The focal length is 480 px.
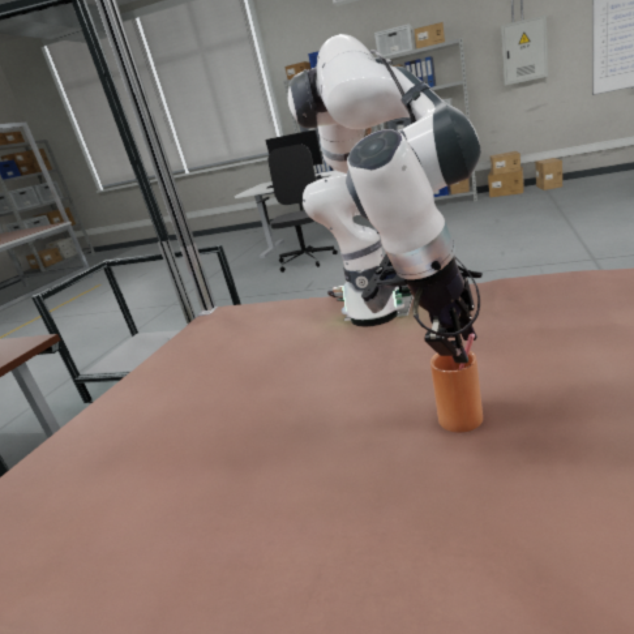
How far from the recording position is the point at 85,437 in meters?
1.16

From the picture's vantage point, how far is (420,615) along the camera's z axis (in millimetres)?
561

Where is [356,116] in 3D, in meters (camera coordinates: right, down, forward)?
(0.074, -0.328, 0.796)

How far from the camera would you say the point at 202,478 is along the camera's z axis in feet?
2.98

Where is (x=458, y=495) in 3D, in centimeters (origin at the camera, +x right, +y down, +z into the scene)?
(22.3, 27.1, 71.4)

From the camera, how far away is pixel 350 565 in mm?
651

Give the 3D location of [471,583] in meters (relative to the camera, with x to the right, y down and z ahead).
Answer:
(0.198, 0.332, 0.579)

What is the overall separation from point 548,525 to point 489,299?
807mm

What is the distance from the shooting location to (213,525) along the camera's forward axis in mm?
790

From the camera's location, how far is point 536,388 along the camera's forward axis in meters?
0.91

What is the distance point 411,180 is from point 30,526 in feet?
2.90

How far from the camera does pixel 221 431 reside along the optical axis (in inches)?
41.01

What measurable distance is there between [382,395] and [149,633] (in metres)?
0.57

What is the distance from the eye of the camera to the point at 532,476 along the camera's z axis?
0.71m

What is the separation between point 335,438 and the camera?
0.92 metres

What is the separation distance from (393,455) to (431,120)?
541 mm
